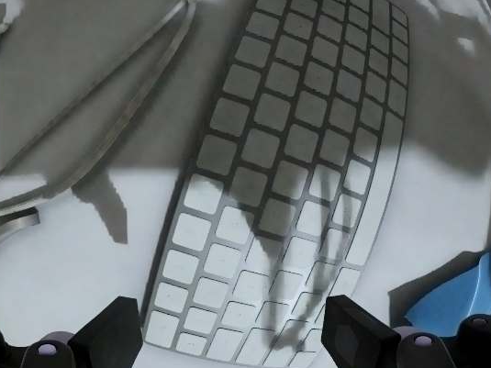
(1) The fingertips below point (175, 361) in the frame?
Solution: no
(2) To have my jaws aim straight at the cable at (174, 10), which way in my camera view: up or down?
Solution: up
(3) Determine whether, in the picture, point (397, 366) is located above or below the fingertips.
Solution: below
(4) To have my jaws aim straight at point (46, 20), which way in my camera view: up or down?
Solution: up
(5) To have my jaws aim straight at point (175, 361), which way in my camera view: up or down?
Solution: down
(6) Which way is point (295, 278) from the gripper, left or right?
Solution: right
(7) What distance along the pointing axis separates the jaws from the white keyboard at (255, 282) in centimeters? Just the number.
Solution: 2.9
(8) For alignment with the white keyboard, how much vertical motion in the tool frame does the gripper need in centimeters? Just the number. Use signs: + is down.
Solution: -0.6
